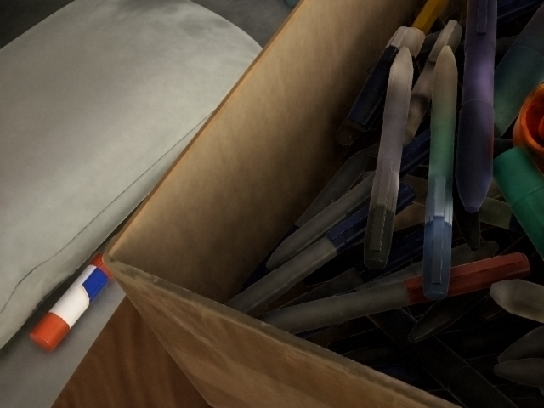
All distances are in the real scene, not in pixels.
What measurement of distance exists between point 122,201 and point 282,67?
0.515 metres

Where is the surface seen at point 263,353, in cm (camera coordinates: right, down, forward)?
(-0.2, 3.4, 15.8)

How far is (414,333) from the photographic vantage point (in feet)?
0.681

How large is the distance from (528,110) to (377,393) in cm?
12.2

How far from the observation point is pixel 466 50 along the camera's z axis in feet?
0.806

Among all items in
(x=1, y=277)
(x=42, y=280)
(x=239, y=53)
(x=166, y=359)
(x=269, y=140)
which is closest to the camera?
(x=269, y=140)

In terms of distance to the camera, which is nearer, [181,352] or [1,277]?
[181,352]

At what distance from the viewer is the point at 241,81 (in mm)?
191

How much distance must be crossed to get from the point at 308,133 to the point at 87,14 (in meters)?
0.677

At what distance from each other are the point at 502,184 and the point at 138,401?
15.4 centimetres

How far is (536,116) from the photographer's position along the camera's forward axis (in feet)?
0.720

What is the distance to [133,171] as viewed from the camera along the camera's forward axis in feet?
2.289

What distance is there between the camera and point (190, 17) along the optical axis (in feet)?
2.674

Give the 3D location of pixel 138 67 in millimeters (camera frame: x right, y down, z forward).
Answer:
(-145, -148, 741)

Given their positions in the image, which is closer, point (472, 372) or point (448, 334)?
point (472, 372)

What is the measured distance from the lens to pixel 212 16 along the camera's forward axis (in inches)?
32.74

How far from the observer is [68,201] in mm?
651
